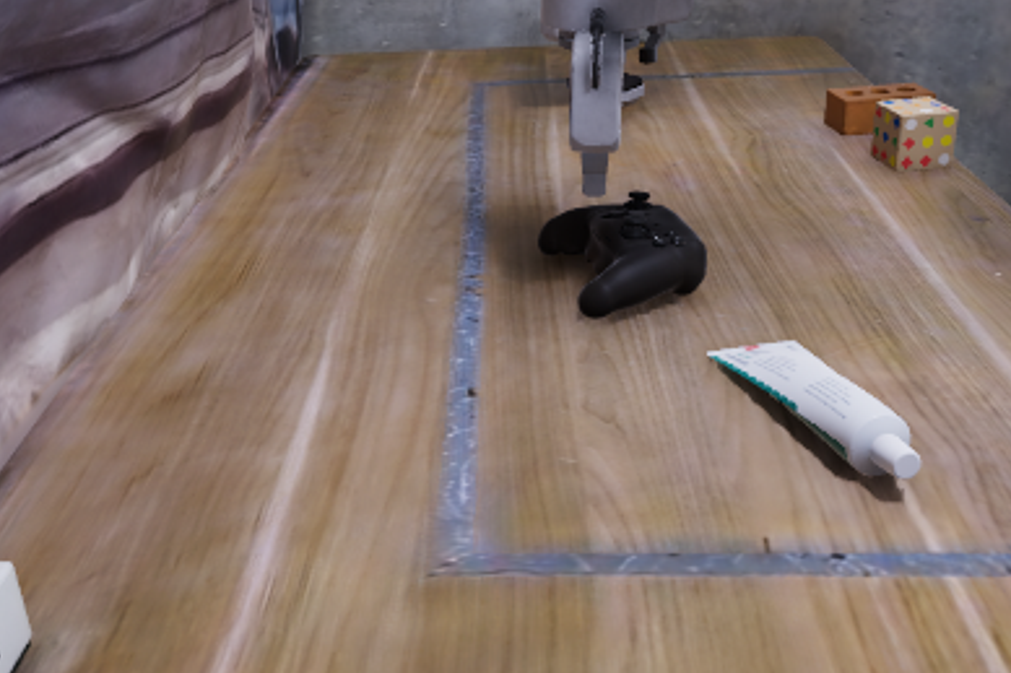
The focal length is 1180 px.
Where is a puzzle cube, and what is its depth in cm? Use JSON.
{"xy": [918, 139], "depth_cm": 111.5}
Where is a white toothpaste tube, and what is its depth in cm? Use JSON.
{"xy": [801, 383], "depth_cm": 70.3}
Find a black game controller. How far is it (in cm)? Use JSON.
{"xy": [653, 248], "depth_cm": 86.6}
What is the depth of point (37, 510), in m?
0.67
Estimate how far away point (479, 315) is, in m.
0.88
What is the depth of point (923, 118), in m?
1.11
